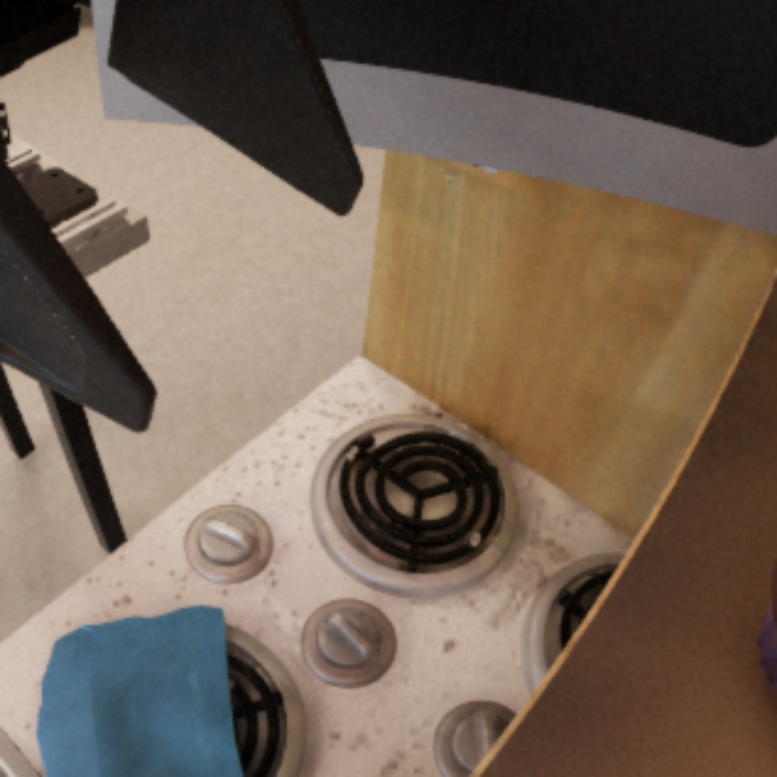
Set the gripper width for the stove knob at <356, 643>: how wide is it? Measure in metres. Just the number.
0.035

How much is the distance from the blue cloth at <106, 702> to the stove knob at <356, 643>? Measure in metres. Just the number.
0.135

